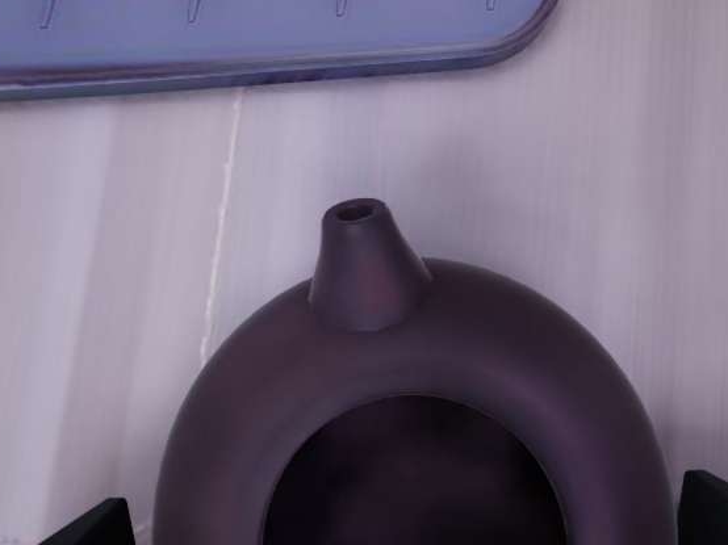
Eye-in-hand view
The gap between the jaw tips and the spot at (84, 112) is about 10.8cm.
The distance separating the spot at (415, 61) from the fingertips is 8.8cm.
